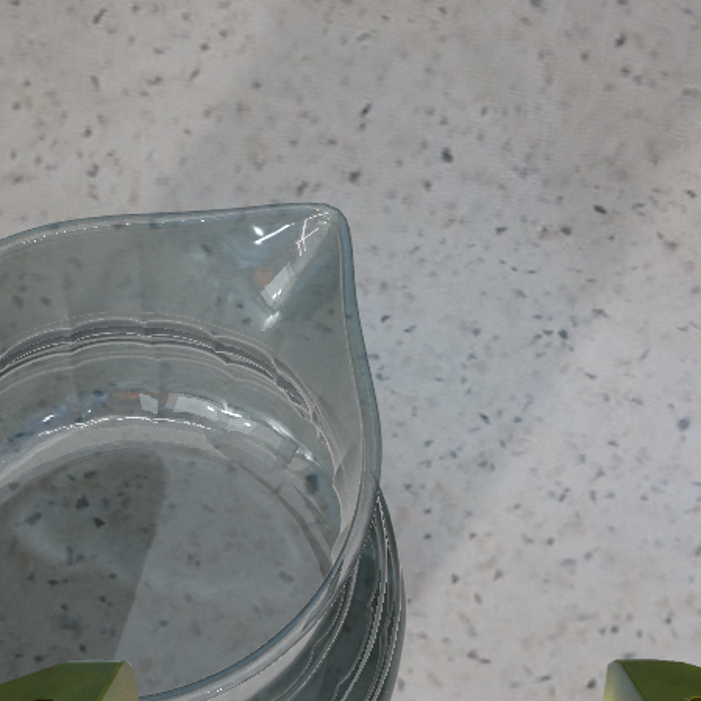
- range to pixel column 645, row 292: 299 mm
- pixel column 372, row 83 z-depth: 322 mm
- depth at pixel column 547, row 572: 258 mm
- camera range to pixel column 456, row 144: 315 mm
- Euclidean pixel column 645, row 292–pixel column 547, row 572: 84 mm
